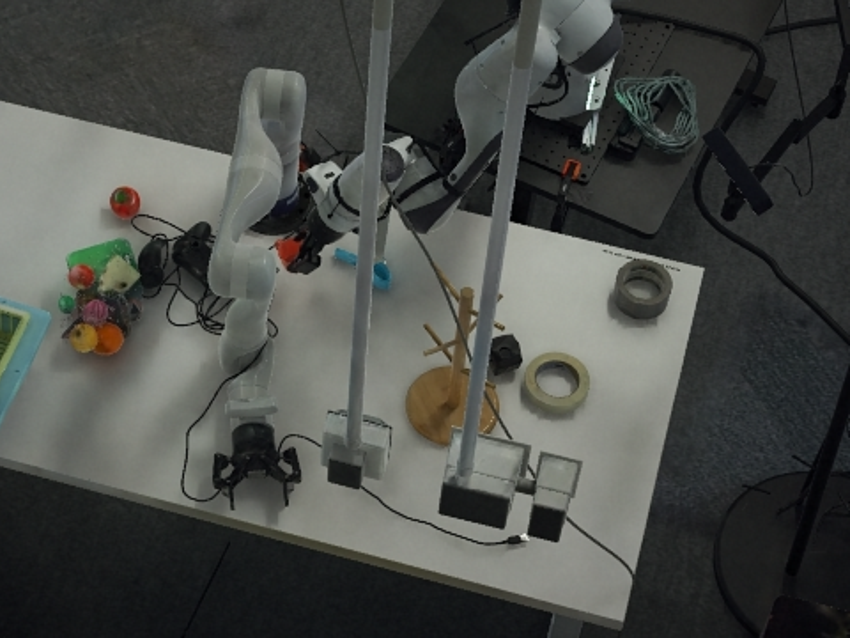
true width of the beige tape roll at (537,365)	0.12 m.
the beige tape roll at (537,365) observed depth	3.85 m.
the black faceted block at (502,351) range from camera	3.84 m.
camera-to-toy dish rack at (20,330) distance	3.78 m.
